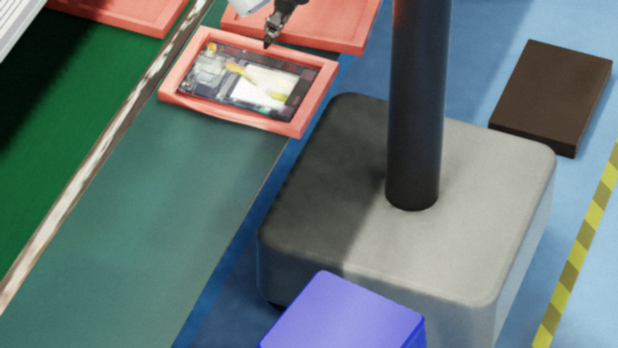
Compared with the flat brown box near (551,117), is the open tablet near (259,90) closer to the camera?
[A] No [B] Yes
B
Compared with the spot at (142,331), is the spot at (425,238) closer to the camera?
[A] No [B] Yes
A
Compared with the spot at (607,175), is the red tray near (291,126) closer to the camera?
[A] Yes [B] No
A
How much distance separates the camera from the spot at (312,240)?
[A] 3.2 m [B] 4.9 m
B
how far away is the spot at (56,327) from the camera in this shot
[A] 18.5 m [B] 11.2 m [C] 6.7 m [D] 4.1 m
D
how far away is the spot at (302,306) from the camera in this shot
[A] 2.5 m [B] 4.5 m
B
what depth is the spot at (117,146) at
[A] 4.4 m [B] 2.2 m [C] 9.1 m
A
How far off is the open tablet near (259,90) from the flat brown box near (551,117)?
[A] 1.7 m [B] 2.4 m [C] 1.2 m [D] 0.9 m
C
